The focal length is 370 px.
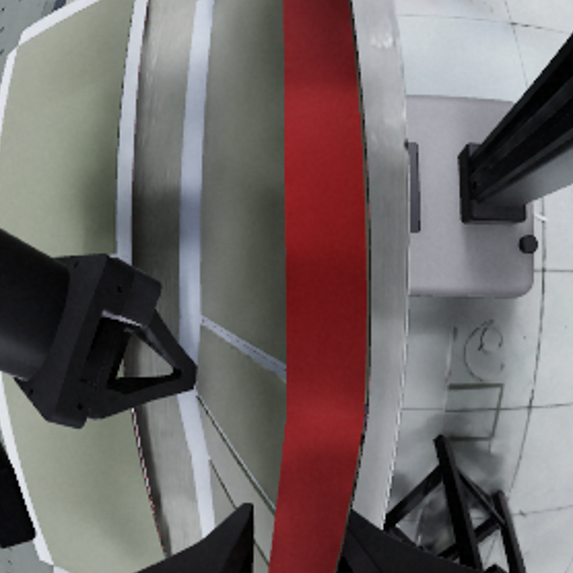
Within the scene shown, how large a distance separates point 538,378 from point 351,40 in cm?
113.4

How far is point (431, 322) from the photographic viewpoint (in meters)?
0.948

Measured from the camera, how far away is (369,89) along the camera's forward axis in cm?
18.9

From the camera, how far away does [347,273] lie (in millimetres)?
67

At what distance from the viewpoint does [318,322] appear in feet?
0.225

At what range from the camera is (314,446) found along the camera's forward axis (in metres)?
0.069

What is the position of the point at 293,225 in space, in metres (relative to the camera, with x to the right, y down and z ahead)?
(0.001, -0.011, 0.069)

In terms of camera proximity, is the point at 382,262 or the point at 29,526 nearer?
the point at 29,526

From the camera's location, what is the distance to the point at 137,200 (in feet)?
0.737

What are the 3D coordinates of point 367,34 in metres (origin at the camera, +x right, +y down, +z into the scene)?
(0.051, -0.153, 0.186)

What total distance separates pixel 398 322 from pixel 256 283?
0.334 feet

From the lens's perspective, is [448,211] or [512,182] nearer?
[512,182]

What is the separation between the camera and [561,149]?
0.991ft

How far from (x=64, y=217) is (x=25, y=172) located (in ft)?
0.240

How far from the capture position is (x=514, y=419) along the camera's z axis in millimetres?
902

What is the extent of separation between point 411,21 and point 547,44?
18.58 inches

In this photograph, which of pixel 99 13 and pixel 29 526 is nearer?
pixel 29 526

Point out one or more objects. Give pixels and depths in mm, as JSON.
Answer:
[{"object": "red cover", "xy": [295, 411], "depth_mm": 70}, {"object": "black stool", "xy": [458, 512], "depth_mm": 632}]
